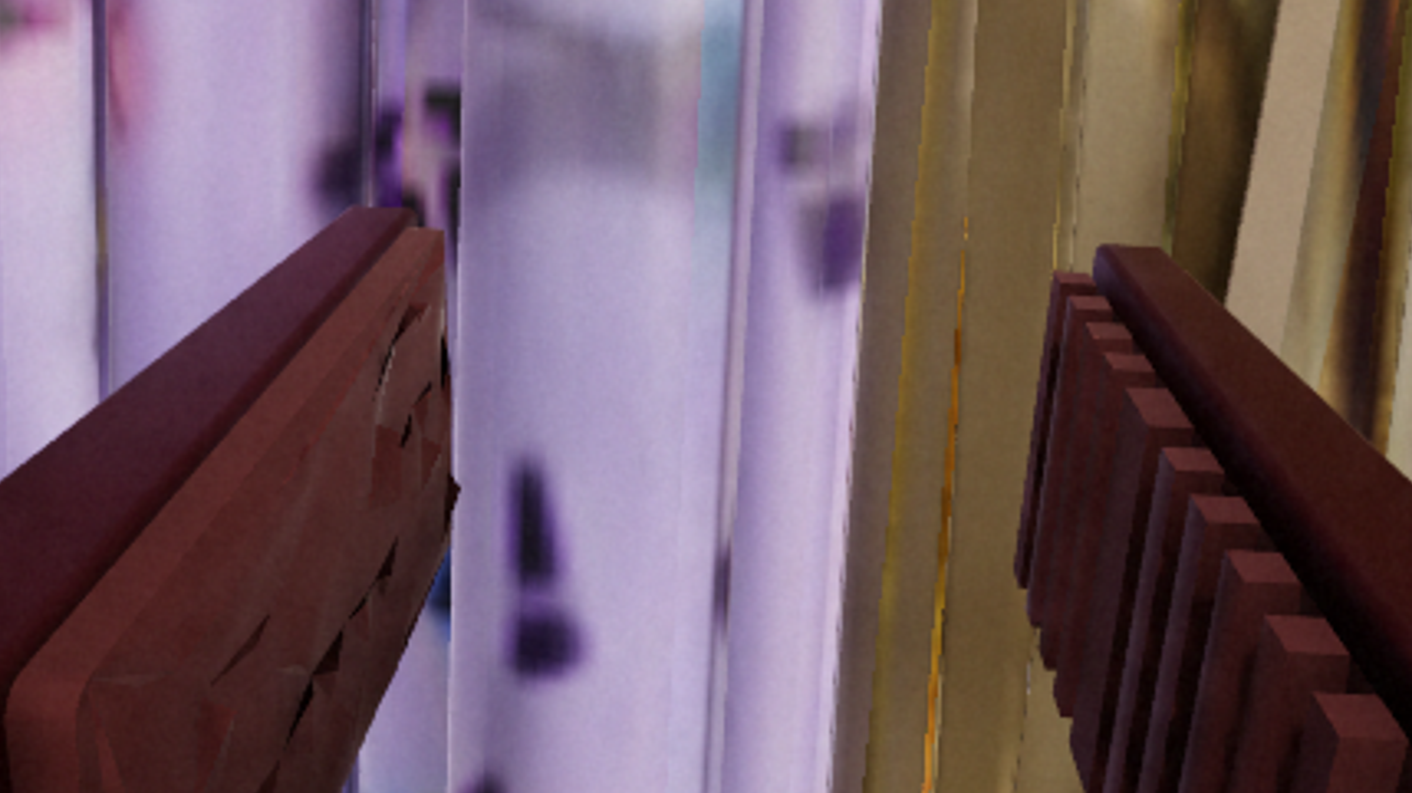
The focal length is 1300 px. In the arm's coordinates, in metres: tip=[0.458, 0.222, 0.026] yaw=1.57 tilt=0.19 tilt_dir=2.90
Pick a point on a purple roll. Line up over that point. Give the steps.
Purple roll: pixel (646, 429)
Going straight down, the gripper lands at: (730, 288)
Error right in the image: about -0.007 m
Error up in the image: about -0.012 m
Image right, in the arm's axes = (cos(yaw), sin(yaw)) = (cos(1.57), sin(1.57)) = (0.001, 1.000)
Image up, in the arm's axes = (-sin(yaw), cos(yaw)) = (-1.000, 0.001)
Move = error right * image right + error up * image up = -0.007 * (0.001, 1.000) + (-0.012) * (-1.000, 0.001) = (0.012, -0.007) m
Goal = tip + move = (0.458, 0.222) + (0.012, -0.007) = (0.470, 0.215) m
Length of the move = sqrt(0.012^2 + (-0.007)^2) = 0.014 m
Lined up before moving (within 0.02 m)? 0.014 < 0.02, so yes
